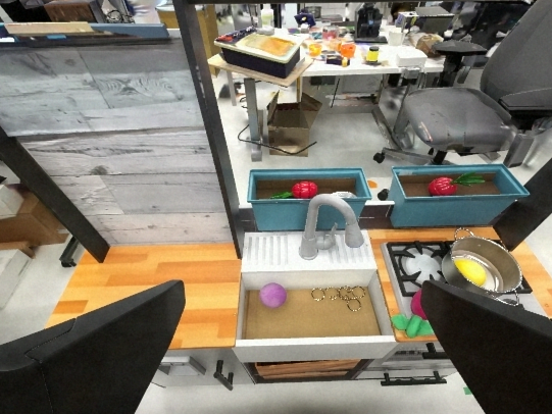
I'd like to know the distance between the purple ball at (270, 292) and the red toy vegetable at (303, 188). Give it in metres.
About 0.263 metres
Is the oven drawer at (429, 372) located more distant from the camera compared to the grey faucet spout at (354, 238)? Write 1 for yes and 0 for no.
1
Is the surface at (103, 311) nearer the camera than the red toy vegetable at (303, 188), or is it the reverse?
The surface at (103, 311)
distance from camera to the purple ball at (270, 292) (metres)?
About 0.637 metres
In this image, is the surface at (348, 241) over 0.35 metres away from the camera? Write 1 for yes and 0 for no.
1
